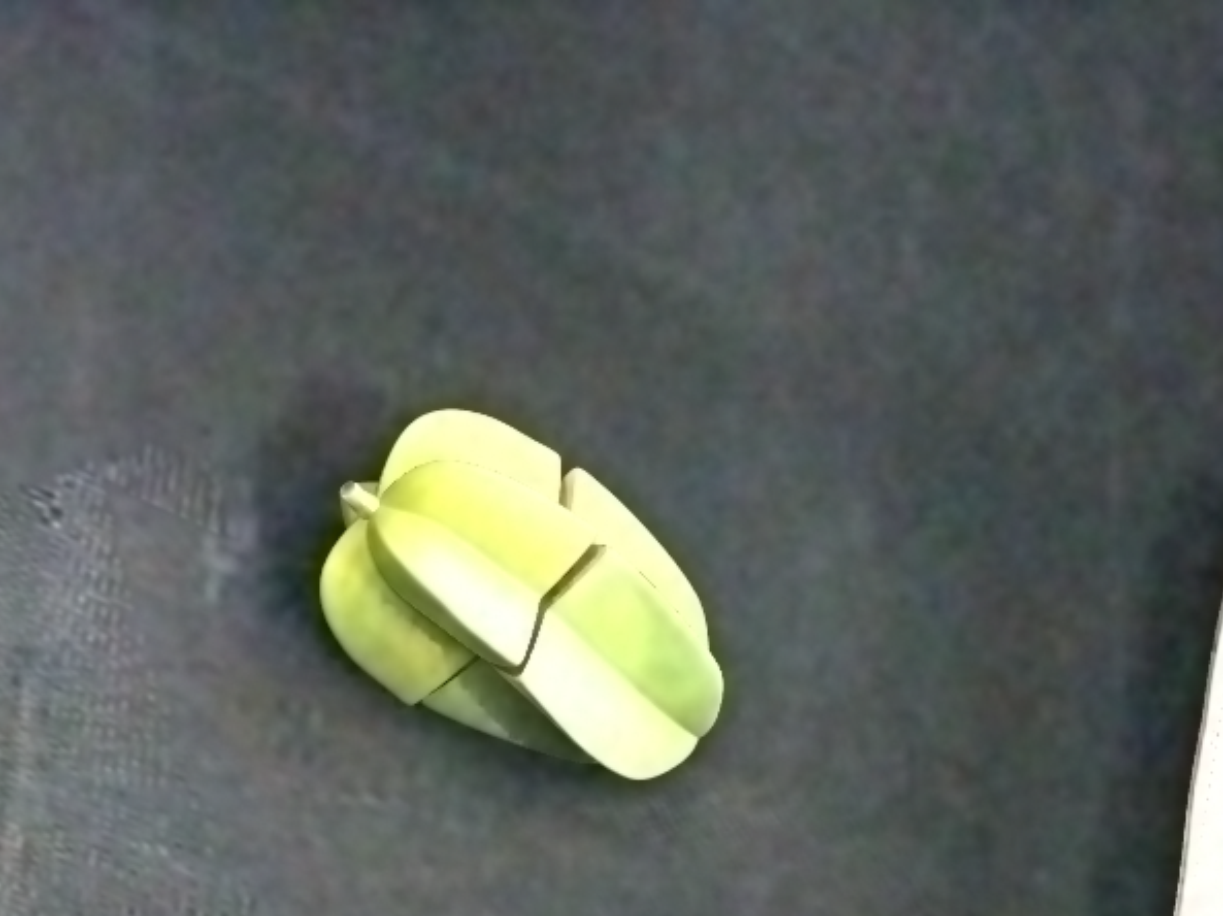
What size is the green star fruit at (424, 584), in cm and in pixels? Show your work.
True span: about 4.8 cm
Endpoints: (370, 676), (517, 431)
Span in the image = sqrt((517 - 370)^2 + (676 - 431)^2) = 286 px
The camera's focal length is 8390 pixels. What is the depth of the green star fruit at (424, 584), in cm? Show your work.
Depth = focal length * true span / span in the image = 8390 * 4.8 / 286 = 140.8 cm
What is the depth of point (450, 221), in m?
1.459
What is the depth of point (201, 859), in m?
1.375
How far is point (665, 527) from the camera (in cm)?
146.4
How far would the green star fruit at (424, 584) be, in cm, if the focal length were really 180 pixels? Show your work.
Depth = focal length * true span / span in the image = 180 * 4.8 / 286 = 3.0 cm
